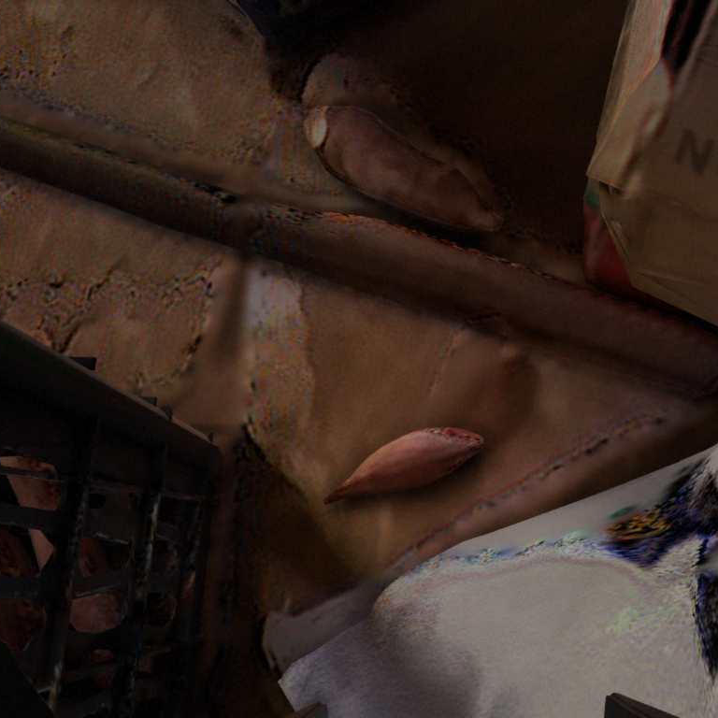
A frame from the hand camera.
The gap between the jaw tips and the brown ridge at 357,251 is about 30.0cm.
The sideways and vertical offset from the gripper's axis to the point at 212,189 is 15.0cm to the left and 6.7cm up.
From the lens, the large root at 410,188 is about 39.8cm away.
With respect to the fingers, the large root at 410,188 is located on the left.
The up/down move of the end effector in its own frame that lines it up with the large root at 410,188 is 7.1cm up.
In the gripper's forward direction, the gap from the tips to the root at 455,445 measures 21.3cm.
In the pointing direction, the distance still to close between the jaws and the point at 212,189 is 32.4cm.
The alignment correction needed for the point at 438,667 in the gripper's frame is 0.7cm to the left and 12.8cm down.
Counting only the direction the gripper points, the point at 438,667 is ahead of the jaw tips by 12.9cm.
